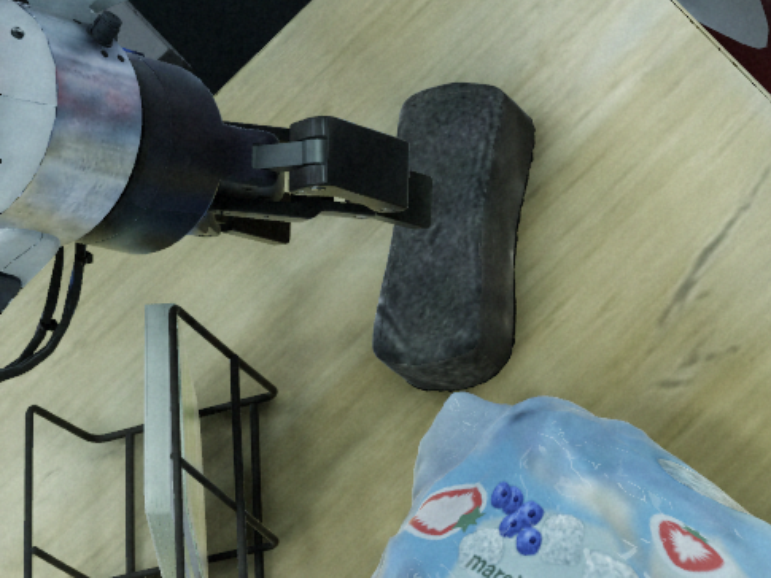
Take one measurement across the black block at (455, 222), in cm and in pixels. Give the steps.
Real size ~ 13.1 cm
Endpoints: (438, 390), (470, 82)
Apparent size = sqrt((470 - 438)**2 + (390 - 82)**2) = 310 px
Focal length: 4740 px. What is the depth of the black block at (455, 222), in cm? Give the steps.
Depth = focal length * real size / apparent size = 4740 * 13.1 / 310 = 200.3 cm
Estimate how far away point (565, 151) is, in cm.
199.3
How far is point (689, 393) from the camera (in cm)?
192.1
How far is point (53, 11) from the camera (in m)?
1.778
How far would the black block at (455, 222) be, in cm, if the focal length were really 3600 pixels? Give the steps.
Depth = focal length * real size / apparent size = 3600 * 13.1 / 310 = 152.1 cm
